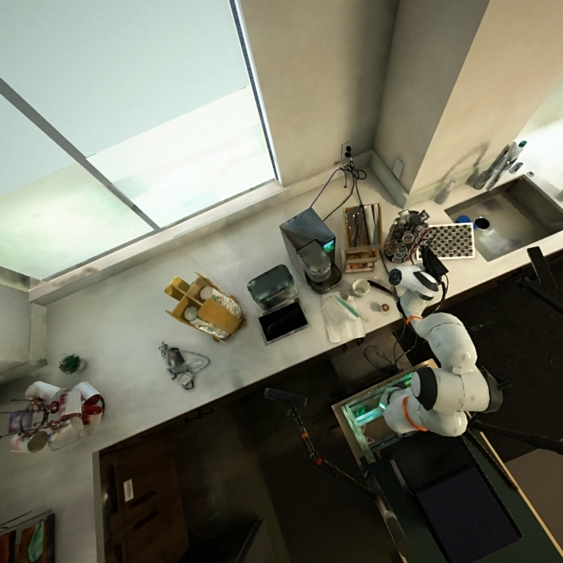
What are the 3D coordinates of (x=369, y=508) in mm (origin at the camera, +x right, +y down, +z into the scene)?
(610, 1581, 1805)

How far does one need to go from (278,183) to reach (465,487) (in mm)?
1803

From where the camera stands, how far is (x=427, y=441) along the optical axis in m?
1.11

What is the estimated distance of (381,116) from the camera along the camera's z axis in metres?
1.48

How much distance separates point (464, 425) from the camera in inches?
28.31

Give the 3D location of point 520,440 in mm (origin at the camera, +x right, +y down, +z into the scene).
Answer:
(859, 572, 930)

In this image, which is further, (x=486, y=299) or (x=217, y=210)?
(x=486, y=299)

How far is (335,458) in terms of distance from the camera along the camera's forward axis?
6.375ft

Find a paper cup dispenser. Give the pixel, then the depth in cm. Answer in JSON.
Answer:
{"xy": [189, 300], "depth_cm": 117.6}

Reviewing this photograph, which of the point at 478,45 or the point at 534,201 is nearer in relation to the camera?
the point at 478,45

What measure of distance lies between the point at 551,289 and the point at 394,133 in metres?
1.06

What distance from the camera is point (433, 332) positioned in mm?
776

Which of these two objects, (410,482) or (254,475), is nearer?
(410,482)

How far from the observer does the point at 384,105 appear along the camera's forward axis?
4.639ft

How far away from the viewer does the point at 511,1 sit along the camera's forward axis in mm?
787

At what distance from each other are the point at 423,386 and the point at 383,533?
1.78 m

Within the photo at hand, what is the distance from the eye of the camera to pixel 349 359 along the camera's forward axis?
2.18 meters

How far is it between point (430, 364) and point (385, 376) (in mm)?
763
